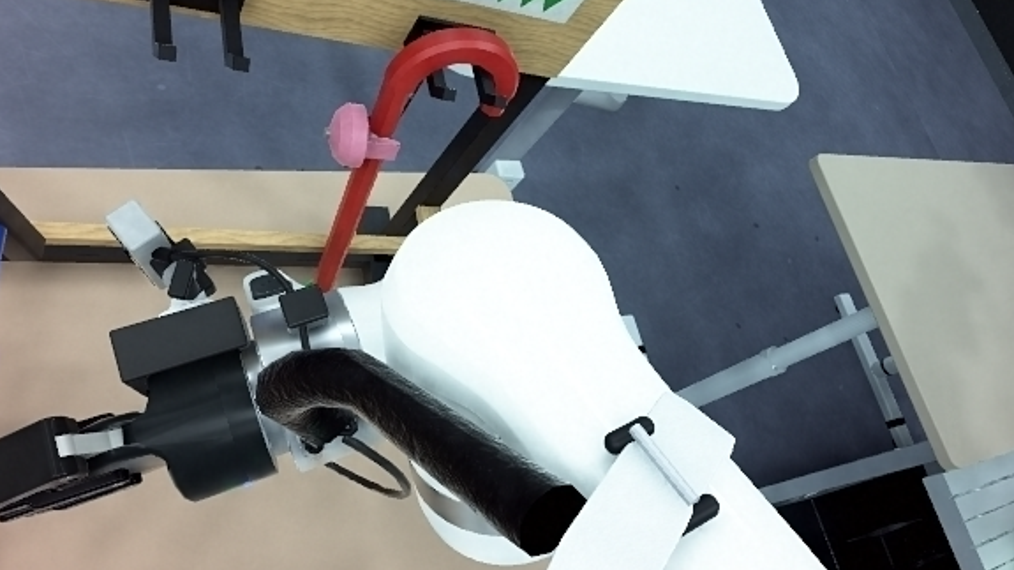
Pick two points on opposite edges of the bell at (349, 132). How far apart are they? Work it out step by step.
Physical span ≈ 3.7 cm
Endpoints: (333, 115), (374, 158)
Span in pixels = √((374 − 333)² + (158 − 115)²) = 59 px
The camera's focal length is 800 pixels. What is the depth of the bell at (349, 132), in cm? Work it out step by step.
Distance = focal length × physical span ÷ span in pixels = 800 × 3.7 ÷ 59 = 50.2 cm
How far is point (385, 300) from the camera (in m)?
0.314
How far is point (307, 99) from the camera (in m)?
1.983
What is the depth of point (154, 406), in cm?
38.4
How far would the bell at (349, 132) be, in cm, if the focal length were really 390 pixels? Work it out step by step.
Distance = focal length × physical span ÷ span in pixels = 390 × 3.7 ÷ 59 = 24.5 cm
